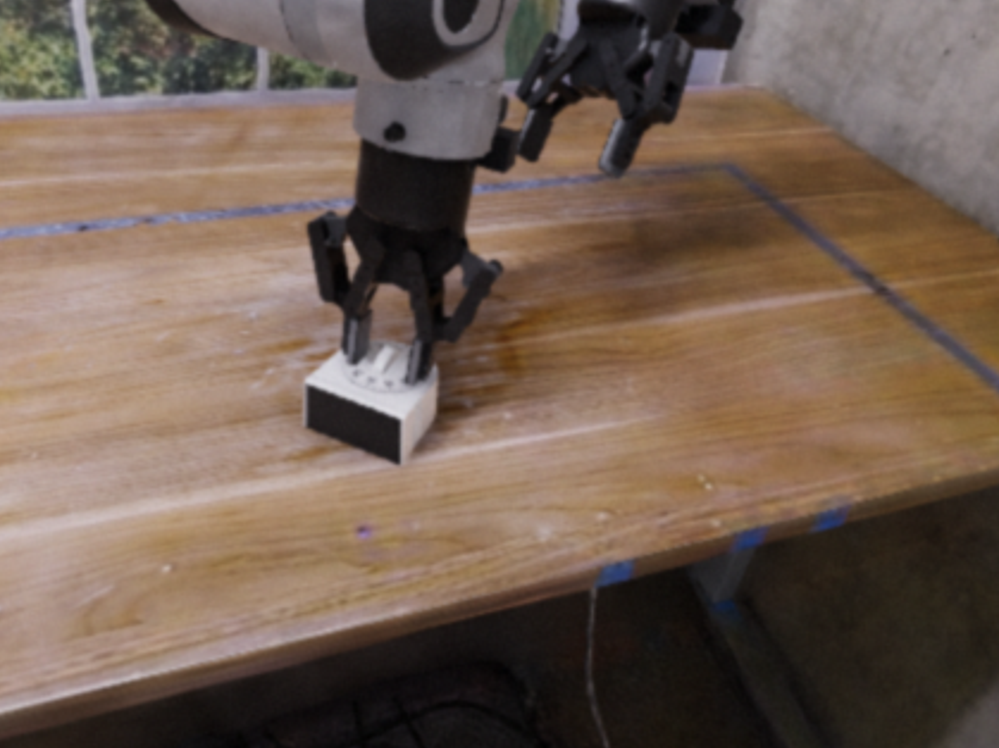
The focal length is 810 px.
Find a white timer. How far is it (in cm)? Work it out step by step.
Location: (396, 420)
Edge pixels: (315, 369), (433, 417)
Size in the image = √((433 - 315)² + (417 - 369)²) = 127 px
True size ≈ 9.3 cm
Distance = focal length · true size / size in the image = 810 · 9.3 / 127 = 59.3 cm
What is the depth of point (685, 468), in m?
0.59
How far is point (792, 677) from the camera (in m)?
1.32
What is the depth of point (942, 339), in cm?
75.1
